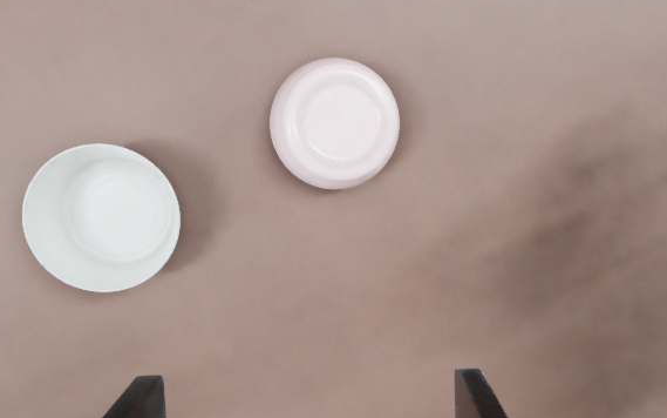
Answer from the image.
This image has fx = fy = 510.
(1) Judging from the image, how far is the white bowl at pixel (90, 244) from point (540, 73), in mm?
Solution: 445 millimetres
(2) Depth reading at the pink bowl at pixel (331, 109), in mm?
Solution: 418 millimetres
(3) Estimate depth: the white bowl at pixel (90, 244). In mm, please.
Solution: 454 millimetres
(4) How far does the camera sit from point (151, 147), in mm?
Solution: 453 millimetres
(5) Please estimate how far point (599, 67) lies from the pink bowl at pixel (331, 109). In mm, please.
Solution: 276 millimetres
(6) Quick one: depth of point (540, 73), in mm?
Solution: 481 millimetres
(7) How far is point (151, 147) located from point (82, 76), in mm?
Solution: 81 millimetres
